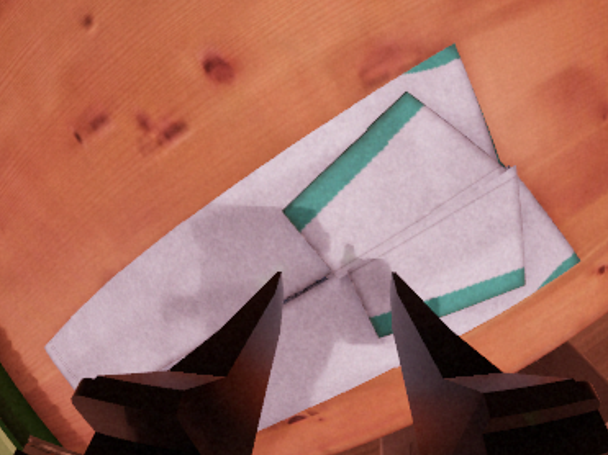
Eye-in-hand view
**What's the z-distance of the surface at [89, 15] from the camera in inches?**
9.8 inches

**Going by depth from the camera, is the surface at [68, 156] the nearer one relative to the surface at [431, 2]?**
no

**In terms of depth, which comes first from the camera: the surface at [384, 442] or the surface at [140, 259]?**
the surface at [140, 259]

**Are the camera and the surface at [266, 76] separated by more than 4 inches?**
yes

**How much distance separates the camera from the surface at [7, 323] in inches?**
12.9 inches

